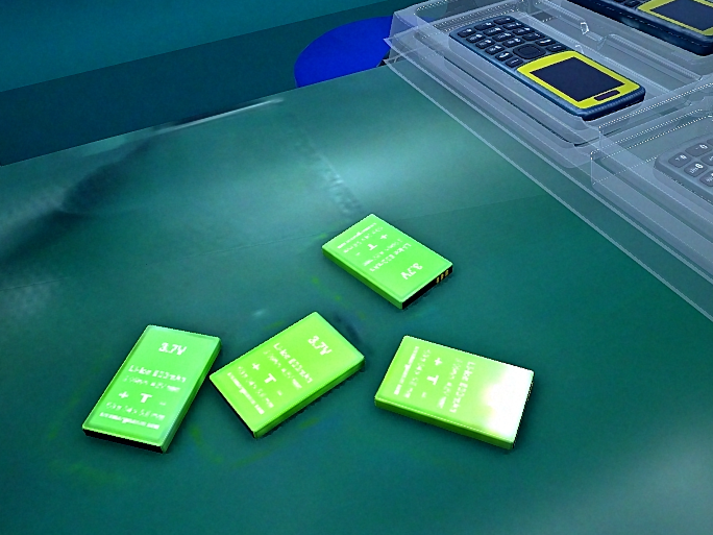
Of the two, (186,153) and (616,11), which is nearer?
(186,153)

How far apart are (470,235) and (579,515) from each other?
5.63 inches

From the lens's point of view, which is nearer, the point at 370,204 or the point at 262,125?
the point at 370,204

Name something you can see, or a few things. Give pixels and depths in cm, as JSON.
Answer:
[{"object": "phone", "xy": [708, 29], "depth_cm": 39.9}, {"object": "green slab", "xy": [375, 260], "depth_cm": 30.7}, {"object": "green battery", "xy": [412, 373], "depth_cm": 25.9}]

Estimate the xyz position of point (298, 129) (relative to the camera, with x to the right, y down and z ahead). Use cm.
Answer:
(-3.5, -8.2, 40.2)

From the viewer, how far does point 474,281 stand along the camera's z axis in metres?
0.30

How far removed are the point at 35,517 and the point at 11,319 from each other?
0.10 meters

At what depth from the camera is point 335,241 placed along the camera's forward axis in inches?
12.52

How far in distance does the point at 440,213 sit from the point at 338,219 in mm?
51

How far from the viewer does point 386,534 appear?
220 millimetres

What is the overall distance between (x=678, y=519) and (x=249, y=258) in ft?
0.67

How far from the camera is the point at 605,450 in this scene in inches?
9.35

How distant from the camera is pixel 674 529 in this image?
21.6cm

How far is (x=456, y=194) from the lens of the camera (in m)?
0.35

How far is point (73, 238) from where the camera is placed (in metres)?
0.34

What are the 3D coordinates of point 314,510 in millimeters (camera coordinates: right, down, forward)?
(-14, 82, 227)

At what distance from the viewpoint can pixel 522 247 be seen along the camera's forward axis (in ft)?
1.04

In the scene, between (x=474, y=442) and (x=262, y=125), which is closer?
(x=474, y=442)
